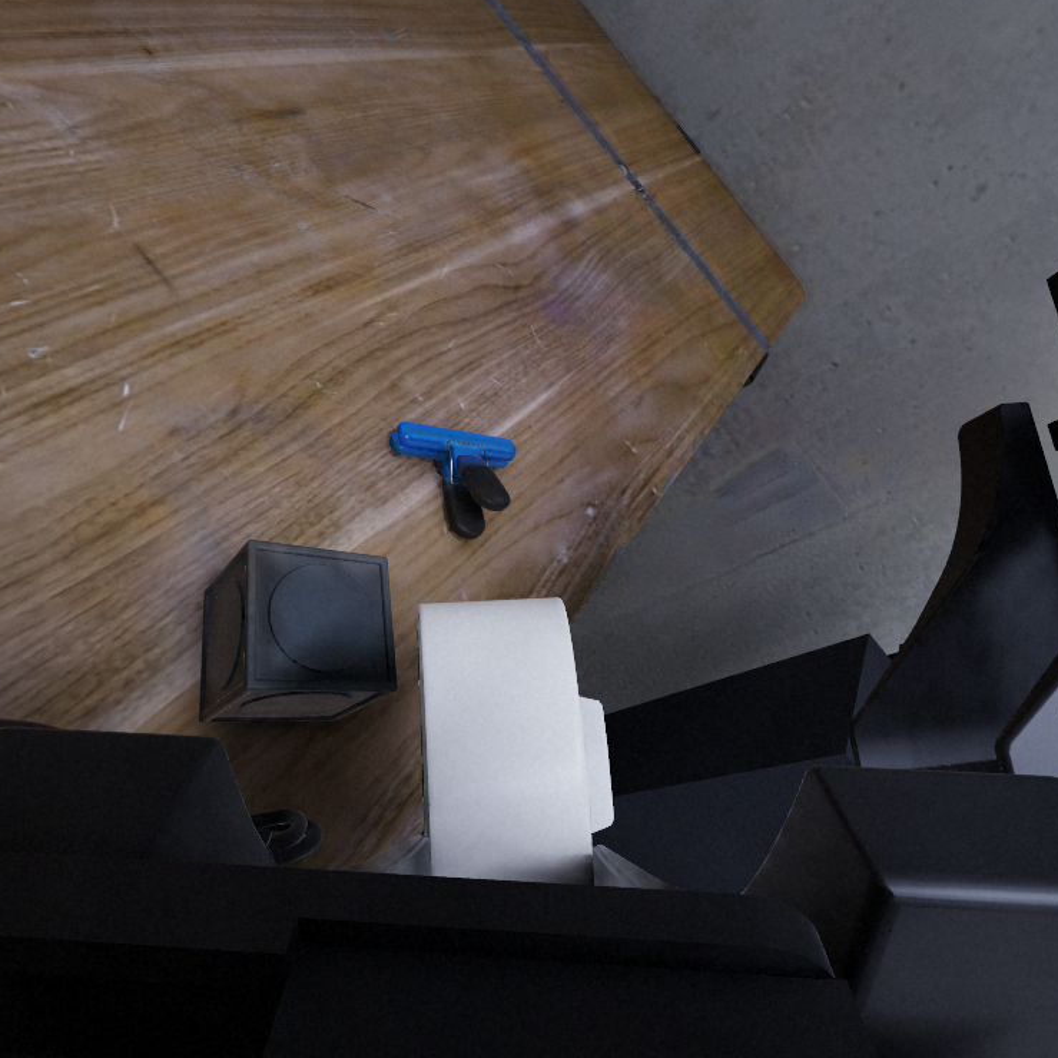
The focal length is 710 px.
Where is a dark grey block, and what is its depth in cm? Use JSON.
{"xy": [299, 634], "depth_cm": 24.5}
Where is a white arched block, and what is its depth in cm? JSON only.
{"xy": [514, 803], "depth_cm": 13.5}
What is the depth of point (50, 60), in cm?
35.8
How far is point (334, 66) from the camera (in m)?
0.501
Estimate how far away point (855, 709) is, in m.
0.541
